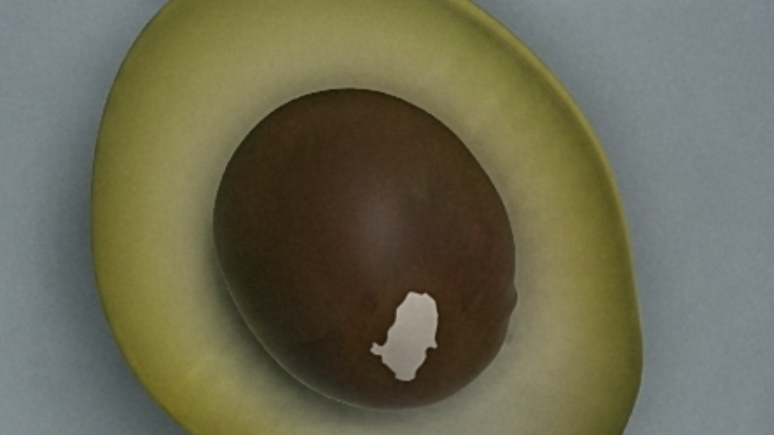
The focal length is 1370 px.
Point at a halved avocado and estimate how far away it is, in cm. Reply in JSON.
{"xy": [322, 275], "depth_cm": 14.9}
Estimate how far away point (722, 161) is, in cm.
19.5
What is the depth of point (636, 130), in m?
0.193
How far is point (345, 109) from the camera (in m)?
0.152
